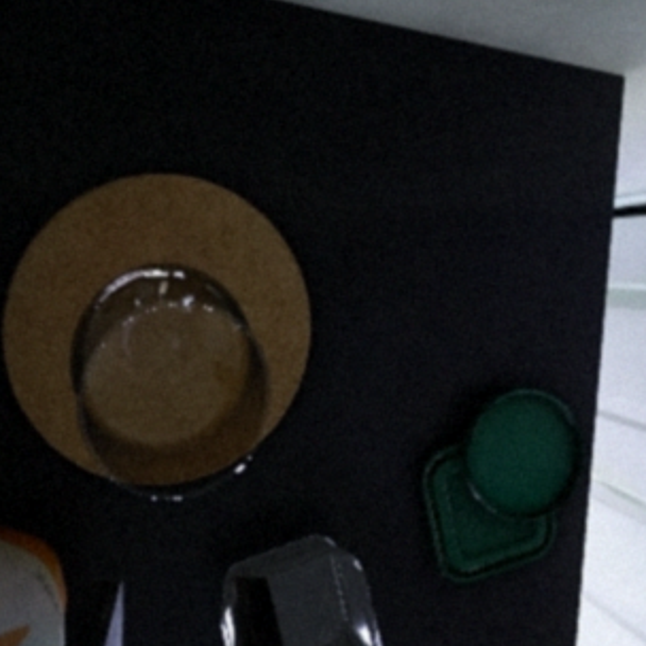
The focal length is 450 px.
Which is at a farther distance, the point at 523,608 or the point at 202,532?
the point at 523,608

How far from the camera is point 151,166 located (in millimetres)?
242

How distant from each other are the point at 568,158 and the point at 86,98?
0.34 m

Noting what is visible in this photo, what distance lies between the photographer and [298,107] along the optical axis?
0.28 m

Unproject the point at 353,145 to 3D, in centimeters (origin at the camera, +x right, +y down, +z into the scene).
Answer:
(1.7, -12.1, 29.6)

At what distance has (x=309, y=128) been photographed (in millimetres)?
282

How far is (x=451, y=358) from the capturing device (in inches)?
13.69

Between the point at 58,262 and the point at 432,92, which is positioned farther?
the point at 432,92

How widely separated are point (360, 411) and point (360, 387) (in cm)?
1.5

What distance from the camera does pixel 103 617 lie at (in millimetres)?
87

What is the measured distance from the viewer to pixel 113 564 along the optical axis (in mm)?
269

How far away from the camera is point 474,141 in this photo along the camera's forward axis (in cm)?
33.4

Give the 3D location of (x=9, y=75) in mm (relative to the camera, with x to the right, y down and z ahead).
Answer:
(-179, -144, 198)

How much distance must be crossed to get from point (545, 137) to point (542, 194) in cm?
4.1

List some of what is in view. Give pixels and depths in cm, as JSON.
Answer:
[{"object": "green round lid", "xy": [508, 443], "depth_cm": 36.3}, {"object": "clear glass jar", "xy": [162, 389], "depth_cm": 24.7}, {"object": "green square lid", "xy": [479, 555], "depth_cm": 36.7}]

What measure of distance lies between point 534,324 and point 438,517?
147 mm

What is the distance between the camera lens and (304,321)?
0.29 m

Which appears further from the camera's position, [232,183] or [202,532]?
[202,532]
